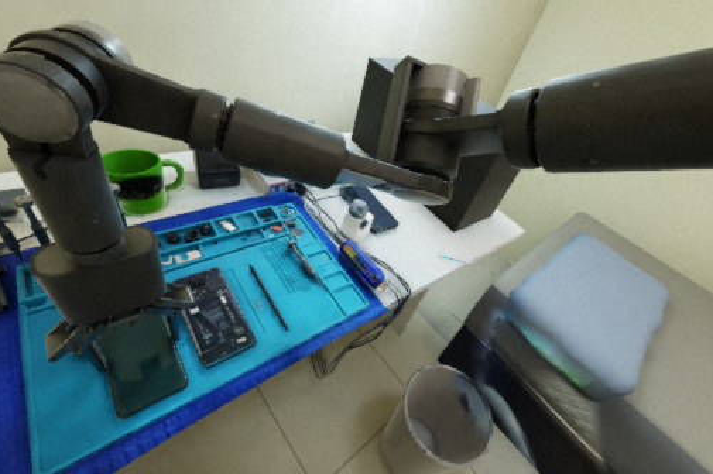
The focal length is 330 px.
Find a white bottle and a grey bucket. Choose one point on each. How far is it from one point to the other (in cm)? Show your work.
White bottle: at (349, 223), depth ≈ 68.2 cm
Grey bucket: at (458, 428), depth ≈ 105.1 cm
Offset in the image plane ≈ 73.1 cm
Depth offset = 105.1 - 68.2 = 36.9 cm
Distance = √(offset in the image plane² + depth offset²) = √(73.1² + 36.9²) = 81.9 cm
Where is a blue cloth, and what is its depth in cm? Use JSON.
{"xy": [134, 449], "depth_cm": 36.6}
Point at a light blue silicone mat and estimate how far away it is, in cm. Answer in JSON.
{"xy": [85, 404], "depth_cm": 38.3}
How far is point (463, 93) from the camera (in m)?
0.366
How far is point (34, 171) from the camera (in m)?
0.223
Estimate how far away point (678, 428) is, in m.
0.839
